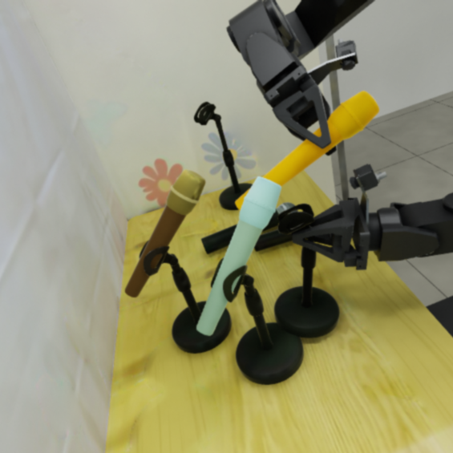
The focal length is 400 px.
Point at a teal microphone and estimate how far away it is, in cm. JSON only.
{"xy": [259, 210], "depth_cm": 50.5}
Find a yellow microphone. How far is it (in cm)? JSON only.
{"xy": [353, 118], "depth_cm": 52.5}
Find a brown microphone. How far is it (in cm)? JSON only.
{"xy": [184, 194], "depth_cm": 57.3}
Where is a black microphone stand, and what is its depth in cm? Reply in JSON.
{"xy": [315, 312], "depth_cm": 66.0}
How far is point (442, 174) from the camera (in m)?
2.253
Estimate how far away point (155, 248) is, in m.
0.599
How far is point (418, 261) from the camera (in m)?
1.762
